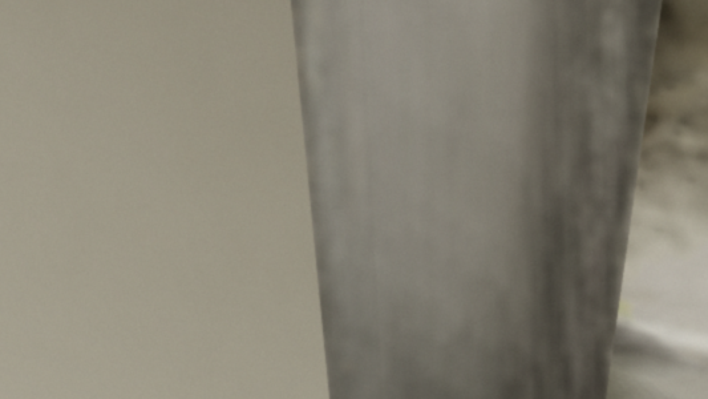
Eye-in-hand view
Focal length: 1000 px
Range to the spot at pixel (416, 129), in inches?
1.2 in
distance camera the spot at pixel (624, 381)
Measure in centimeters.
56.1 cm
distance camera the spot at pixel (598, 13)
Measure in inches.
1.0 in
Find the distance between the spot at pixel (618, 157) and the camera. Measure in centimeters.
3.0 cm
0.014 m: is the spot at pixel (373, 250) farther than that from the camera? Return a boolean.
true
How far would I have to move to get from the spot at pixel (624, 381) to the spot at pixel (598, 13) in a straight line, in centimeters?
56.6 cm
